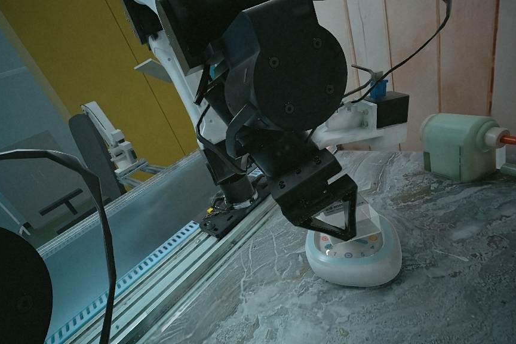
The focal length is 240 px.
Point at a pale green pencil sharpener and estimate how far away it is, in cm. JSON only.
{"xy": [468, 137], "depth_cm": 30.7}
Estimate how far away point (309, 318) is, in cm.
25.6
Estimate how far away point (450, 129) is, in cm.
32.6
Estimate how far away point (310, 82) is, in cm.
13.3
